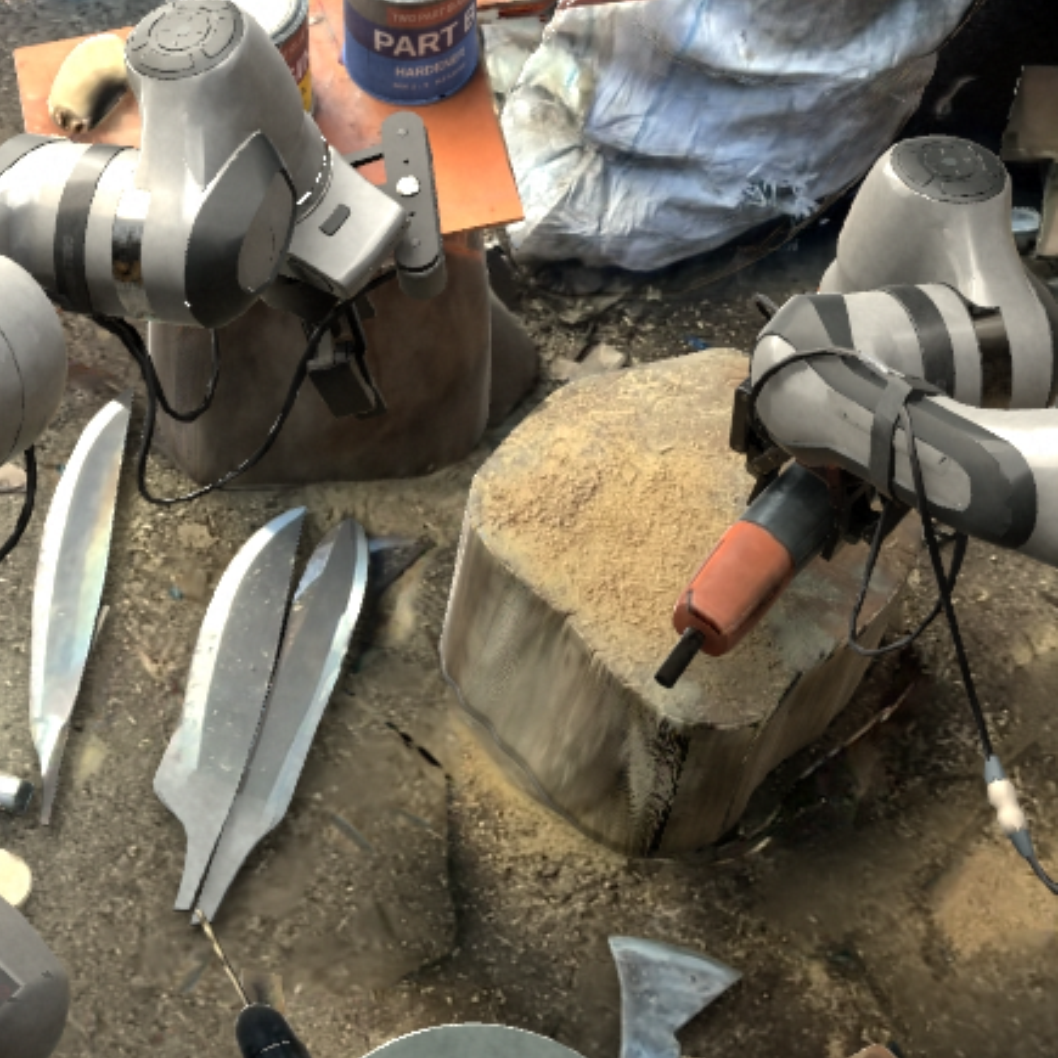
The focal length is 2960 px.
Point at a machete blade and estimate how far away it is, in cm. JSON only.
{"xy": [74, 511], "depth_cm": 227.1}
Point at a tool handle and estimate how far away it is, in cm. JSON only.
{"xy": [15, 801], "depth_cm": 211.6}
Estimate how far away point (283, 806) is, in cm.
210.8
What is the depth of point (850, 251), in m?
1.778
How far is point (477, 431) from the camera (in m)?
2.321
